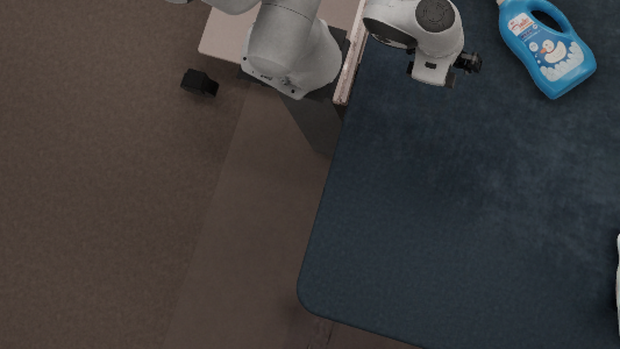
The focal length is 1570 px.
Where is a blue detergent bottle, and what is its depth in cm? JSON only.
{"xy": [568, 63], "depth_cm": 331.4}
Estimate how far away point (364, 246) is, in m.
3.33
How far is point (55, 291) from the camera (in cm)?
414.2
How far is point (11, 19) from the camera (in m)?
4.36
